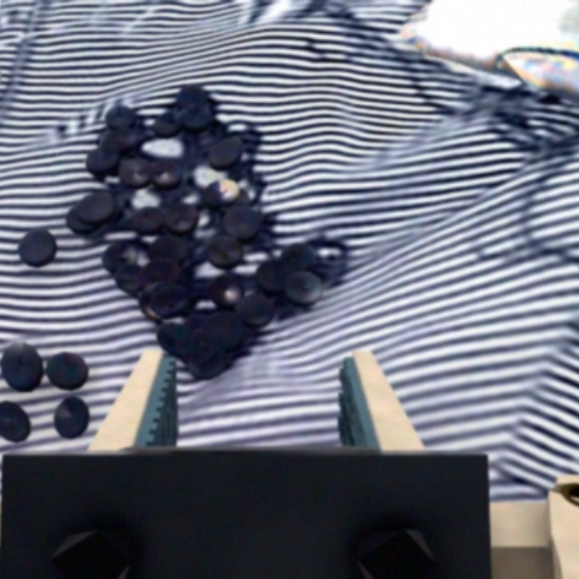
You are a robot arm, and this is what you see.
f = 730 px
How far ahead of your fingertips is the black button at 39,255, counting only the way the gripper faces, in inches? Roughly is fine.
5 in

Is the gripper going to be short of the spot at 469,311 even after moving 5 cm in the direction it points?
yes

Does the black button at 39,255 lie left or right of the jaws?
left

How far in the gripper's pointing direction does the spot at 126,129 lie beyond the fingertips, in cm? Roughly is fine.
16 cm

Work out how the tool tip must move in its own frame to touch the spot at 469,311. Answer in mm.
right by 71 mm; down by 11 mm; forward by 84 mm

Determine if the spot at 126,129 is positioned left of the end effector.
yes

